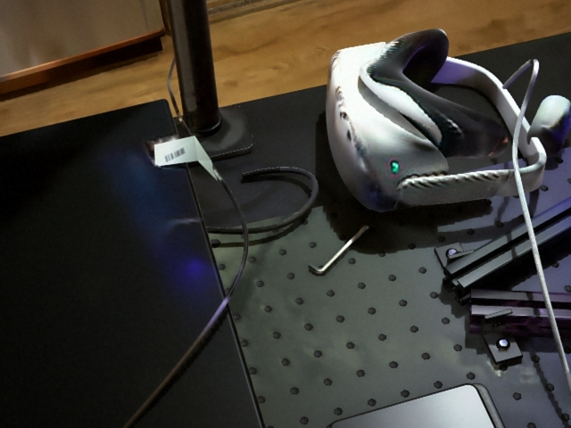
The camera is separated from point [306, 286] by 82 centimeters.
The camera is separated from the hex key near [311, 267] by 83 centimeters.
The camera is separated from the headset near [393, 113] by 82 centimeters.
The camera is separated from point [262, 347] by 78 centimeters.
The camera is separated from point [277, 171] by 91 centimeters.
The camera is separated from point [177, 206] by 78 centimeters.
